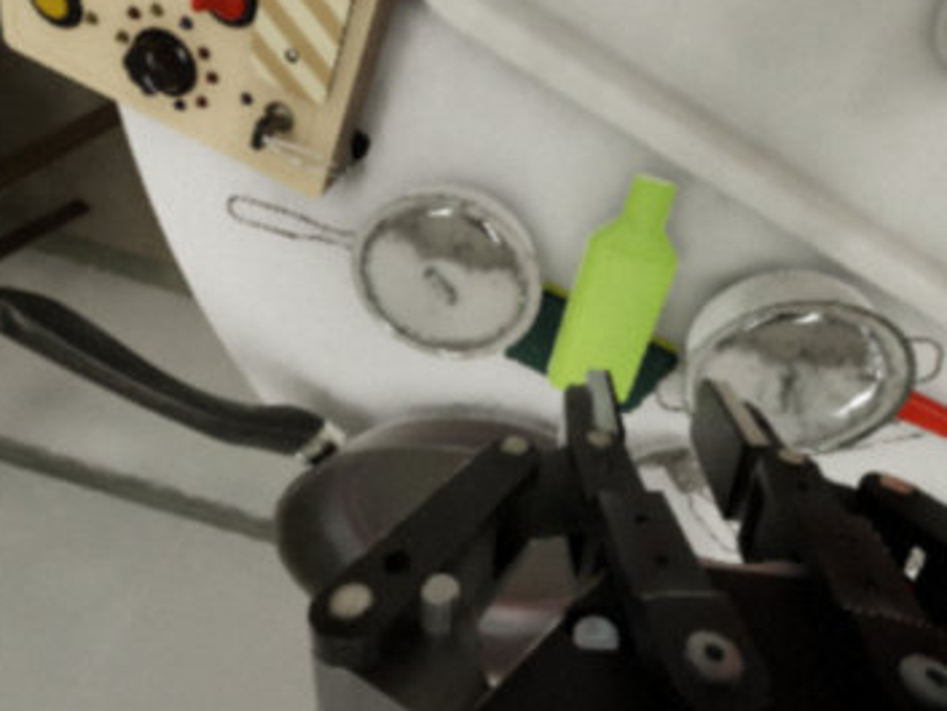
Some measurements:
[request] In 3D, how far are the fingertips from the green bottle located at [615, 320]?
A) 4.1 in
B) 1.8 in
C) 1.2 in
D) 2.7 in
[reply] A)
[request] How far must the end effector move forward until its tips are level with the round silver cookware located at [435, 256]?
A) 2.4 in
B) 4.5 in
[reply] B)
[request] Sighting down the gripper, is the round silver cookware located at [435, 256] within 2 in of that line?
A) Yes
B) No
[reply] B)
[request] What do the fingertips have to move, sideways, up/down and forward/back, to reach point [886, 224]?
A) right: 4.7 in, up: 1.3 in, forward: 4.4 in
B) left: 4.7 in, up: 1.3 in, forward: 4.4 in
C) left: 4.7 in, down: 1.3 in, forward: 4.4 in
D) right: 4.7 in, down: 1.3 in, forward: 4.4 in
[reply] A)
[request] Okay so which is closer to the fingers, point [500, 379] or point [714, 291]?
A) point [500, 379]
B) point [714, 291]
[reply] B)
